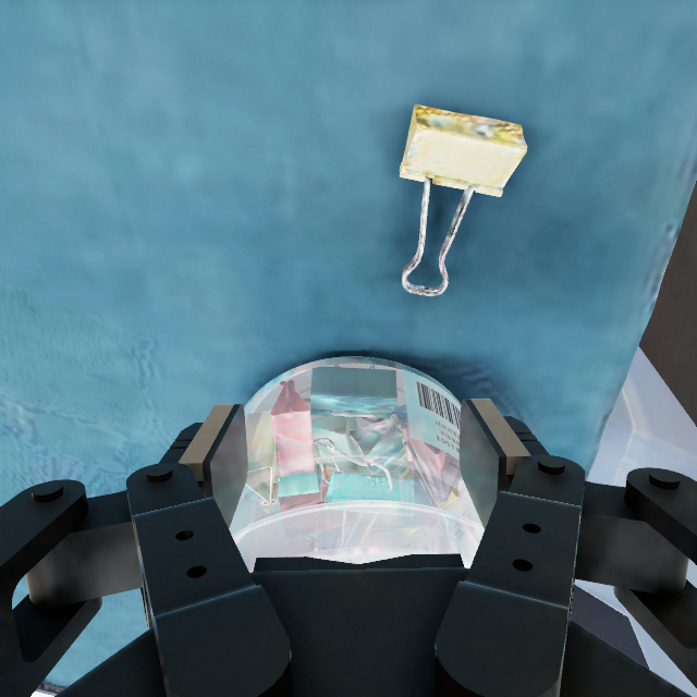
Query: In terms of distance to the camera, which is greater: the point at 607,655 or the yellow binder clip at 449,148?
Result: The yellow binder clip at 449,148 is further.
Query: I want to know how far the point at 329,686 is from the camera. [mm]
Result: 63 millimeters or so.
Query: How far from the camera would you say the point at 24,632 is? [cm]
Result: 9.8 centimeters or so.
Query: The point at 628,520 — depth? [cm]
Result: Close to 10.1 centimeters.
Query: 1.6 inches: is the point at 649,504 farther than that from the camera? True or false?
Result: True
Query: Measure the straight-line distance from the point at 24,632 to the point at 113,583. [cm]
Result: Approximately 1.5 centimeters.
